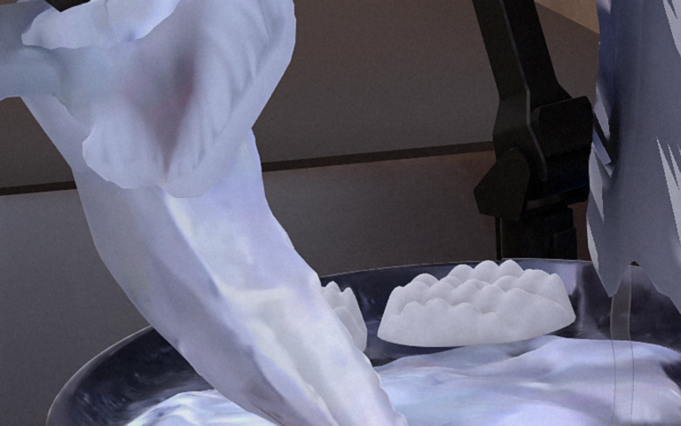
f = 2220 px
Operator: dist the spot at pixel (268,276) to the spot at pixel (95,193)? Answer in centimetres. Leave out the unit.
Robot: 13
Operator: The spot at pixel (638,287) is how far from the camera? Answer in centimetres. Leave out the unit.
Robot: 158
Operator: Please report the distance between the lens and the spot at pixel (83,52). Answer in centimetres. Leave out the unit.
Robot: 111
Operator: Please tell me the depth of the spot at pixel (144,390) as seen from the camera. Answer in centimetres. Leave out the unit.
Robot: 150
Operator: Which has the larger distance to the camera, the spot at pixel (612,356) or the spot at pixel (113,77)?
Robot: spot at pixel (612,356)
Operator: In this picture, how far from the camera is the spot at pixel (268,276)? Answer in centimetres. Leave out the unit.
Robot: 112
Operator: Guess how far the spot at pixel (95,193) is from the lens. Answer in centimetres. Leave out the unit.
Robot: 120
